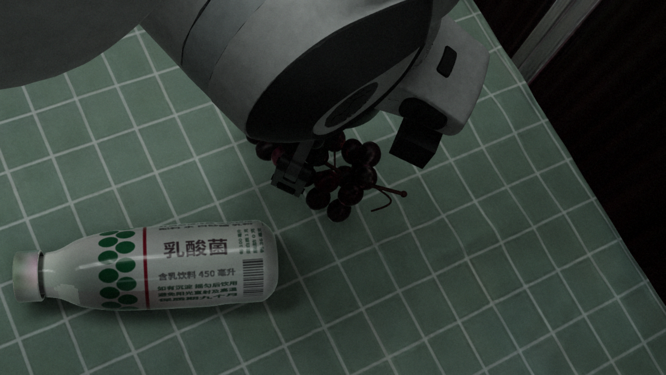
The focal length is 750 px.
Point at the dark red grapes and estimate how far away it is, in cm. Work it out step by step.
Pixel: (320, 196)
Endpoints: (306, 204), (379, 160)
Size in pixels = √((379 - 306)² + (204 - 160)²) = 85 px
Actual size ≈ 7.1 cm
Distance = focal length × actual size / size in pixels = 750 × 7.1 / 85 = 62.6 cm
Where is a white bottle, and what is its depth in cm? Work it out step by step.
Pixel: (185, 270)
Endpoints: (155, 226), (160, 309)
Size in pixels = √((160 - 155)² + (309 - 226)²) = 83 px
Actual size ≈ 6.7 cm
Distance = focal length × actual size / size in pixels = 750 × 6.7 / 83 = 60.5 cm
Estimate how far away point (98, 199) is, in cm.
66.0
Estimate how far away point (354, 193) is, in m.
0.613
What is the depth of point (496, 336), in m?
0.684
